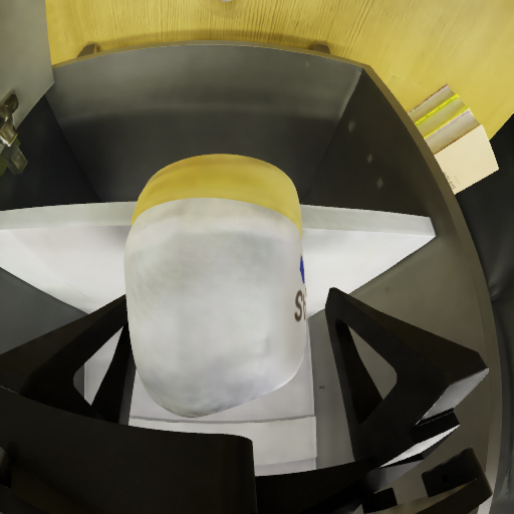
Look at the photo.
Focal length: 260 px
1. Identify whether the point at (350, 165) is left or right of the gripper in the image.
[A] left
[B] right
[B]
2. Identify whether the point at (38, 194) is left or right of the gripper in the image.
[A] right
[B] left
[B]
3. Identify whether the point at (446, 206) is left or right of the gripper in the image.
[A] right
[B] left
[A]
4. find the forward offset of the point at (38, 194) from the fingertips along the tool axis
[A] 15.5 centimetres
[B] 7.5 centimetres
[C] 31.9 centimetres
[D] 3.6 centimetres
[A]
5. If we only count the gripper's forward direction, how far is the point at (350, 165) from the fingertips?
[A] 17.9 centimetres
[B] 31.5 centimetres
[A]
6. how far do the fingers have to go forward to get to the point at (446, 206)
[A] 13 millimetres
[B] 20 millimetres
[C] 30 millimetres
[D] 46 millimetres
[C]
